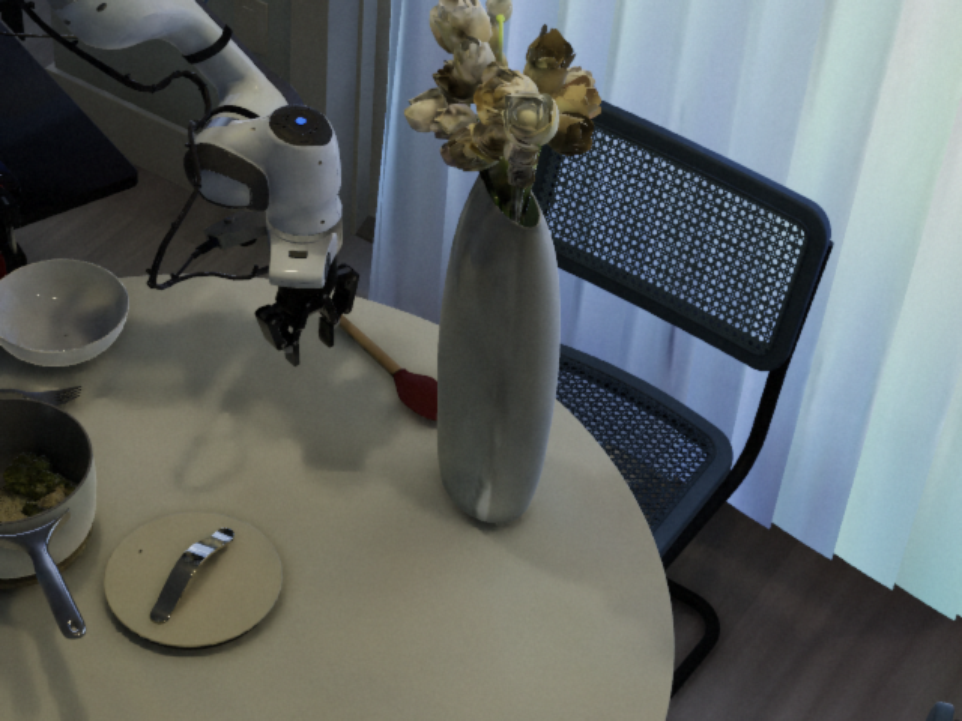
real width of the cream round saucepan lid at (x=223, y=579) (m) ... 0.2
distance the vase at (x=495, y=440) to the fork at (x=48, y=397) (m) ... 0.6
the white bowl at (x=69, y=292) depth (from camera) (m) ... 2.7
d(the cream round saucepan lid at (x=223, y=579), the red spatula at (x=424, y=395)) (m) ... 0.4
